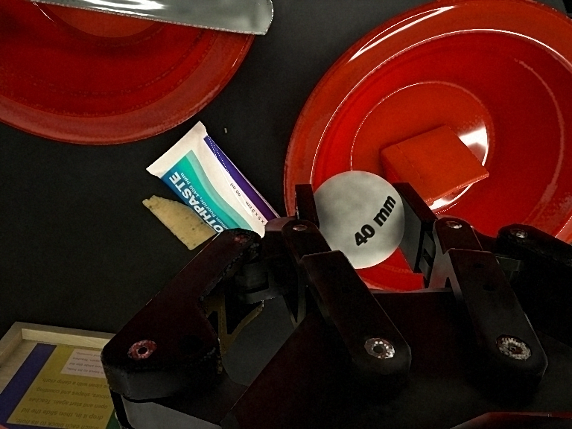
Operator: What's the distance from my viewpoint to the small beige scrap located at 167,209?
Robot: 10.5 in.
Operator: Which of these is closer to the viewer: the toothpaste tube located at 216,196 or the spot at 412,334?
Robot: The spot at 412,334.
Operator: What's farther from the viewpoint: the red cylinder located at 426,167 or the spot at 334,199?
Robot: The red cylinder located at 426,167.
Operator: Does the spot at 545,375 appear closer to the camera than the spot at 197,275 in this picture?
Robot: Yes.
